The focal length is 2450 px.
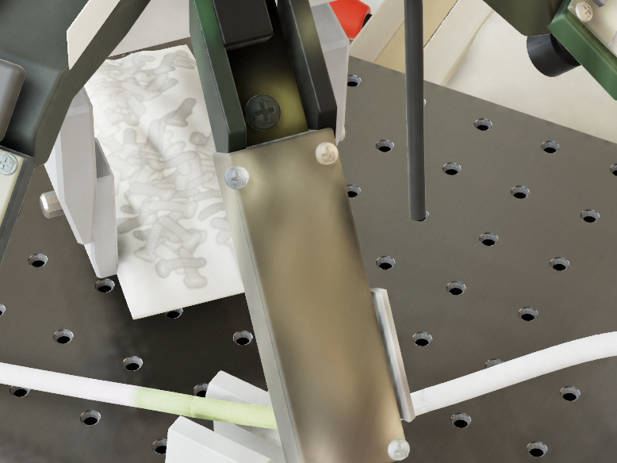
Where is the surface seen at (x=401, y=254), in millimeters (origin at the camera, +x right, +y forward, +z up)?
(31, 803, -7)

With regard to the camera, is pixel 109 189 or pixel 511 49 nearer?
pixel 109 189

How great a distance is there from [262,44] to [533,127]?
24.2 centimetres

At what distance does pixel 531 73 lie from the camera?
2.931 feet

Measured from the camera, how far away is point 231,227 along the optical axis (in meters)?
0.630

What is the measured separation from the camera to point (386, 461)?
24.82 inches

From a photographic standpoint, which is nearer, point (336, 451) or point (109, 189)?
point (336, 451)

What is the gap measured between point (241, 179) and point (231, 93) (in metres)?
0.022

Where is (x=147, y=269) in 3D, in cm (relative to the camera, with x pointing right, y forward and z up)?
(-5.0, 75.8, -1.2)

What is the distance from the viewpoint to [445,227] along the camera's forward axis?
2.663 ft

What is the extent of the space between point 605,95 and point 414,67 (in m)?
0.230

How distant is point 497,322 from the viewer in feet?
2.560

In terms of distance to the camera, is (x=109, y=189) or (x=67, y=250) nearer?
(x=109, y=189)

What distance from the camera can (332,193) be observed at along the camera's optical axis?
2.039 feet

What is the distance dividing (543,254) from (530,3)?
0.199 meters

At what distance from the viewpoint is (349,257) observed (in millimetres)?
624

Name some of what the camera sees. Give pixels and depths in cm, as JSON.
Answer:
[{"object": "white cable", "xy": [515, 367], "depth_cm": 66.2}]

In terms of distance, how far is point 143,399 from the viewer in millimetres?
715
